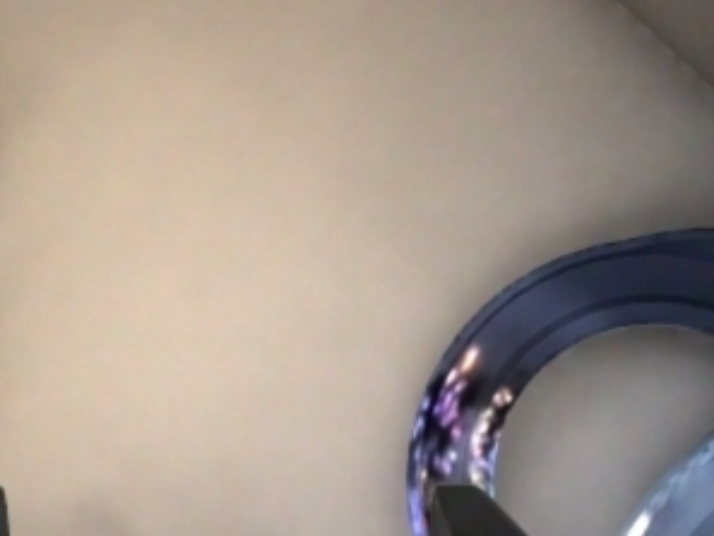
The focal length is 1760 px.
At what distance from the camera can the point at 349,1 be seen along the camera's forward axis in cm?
26.3

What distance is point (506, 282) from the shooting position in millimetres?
263

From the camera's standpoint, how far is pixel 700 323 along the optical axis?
0.832 feet

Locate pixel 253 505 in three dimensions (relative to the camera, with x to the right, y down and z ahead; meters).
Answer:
(-0.015, 0.035, 0.258)

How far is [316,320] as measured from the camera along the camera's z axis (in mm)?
260

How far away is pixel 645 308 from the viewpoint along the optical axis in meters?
0.254

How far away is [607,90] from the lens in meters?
0.265

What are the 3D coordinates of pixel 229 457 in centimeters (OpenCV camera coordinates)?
(-1.9, 2.8, 25.8)

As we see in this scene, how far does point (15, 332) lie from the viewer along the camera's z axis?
257 mm

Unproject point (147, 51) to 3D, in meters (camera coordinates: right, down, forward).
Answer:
(-0.031, -0.032, 0.261)

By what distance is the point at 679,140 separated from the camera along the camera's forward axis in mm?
266

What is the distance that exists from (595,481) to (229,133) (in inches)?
2.94

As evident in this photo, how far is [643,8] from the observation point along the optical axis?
260mm

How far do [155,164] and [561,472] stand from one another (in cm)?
7.5

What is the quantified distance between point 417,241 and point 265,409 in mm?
34
